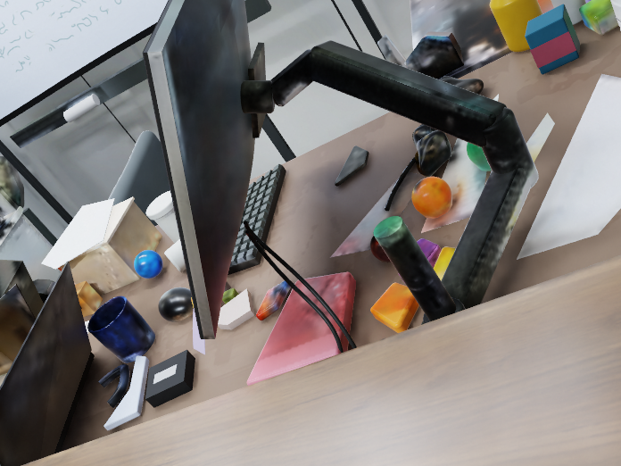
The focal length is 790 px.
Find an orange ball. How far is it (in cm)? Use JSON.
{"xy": [433, 195], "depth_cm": 112.5}
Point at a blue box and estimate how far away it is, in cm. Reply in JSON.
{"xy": [548, 31], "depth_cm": 122.2}
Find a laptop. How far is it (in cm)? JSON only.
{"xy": [35, 432], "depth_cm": 118.7}
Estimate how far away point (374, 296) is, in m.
1.099
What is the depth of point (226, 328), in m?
1.255
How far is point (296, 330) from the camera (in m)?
1.101
